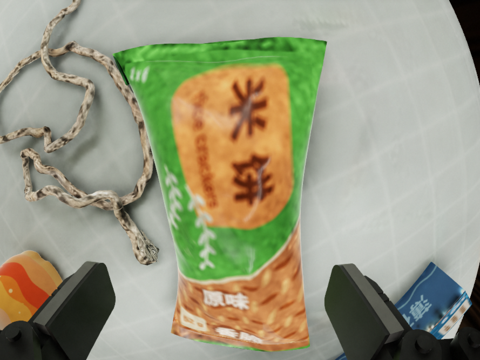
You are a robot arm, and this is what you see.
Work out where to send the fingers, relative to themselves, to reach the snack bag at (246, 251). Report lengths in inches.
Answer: Right 0.5 in, up 0.2 in, forward 0.6 in
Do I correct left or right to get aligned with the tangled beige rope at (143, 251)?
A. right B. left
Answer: B. left
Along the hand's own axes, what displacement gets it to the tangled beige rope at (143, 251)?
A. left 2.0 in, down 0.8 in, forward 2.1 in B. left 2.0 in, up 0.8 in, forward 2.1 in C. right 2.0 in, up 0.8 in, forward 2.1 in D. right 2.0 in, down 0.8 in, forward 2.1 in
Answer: A. left 2.0 in, down 0.8 in, forward 2.1 in
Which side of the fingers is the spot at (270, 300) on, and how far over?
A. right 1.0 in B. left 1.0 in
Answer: A. right 1.0 in
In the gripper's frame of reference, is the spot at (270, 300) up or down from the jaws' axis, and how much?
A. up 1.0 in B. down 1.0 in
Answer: B. down 1.0 in
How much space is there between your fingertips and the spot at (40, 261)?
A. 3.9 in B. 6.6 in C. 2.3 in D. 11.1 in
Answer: B. 6.6 in
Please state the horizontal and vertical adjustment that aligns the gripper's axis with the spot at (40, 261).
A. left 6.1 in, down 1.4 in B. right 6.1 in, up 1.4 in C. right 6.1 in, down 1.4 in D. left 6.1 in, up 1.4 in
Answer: A. left 6.1 in, down 1.4 in
